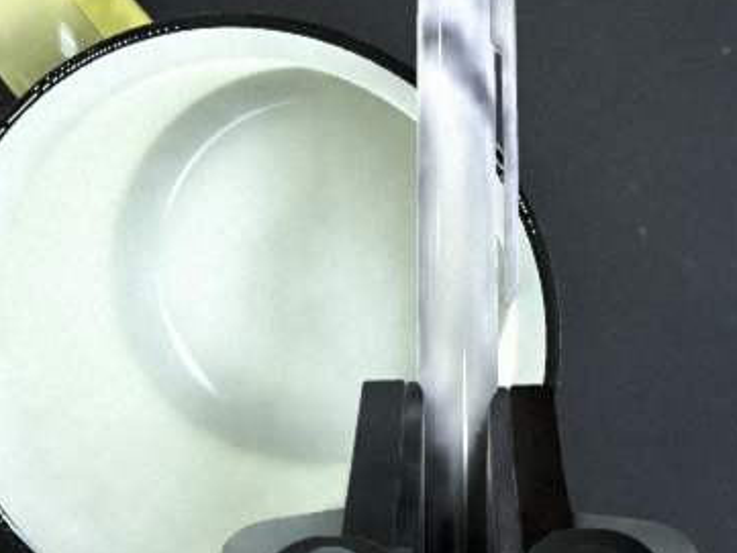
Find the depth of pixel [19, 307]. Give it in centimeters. 25.3 centimeters
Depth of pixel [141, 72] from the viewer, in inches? 9.1 inches
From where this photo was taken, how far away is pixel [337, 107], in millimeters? 301 millimeters
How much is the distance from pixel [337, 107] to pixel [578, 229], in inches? 2.1 inches
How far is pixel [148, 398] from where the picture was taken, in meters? 0.298 meters
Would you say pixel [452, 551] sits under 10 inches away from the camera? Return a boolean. true
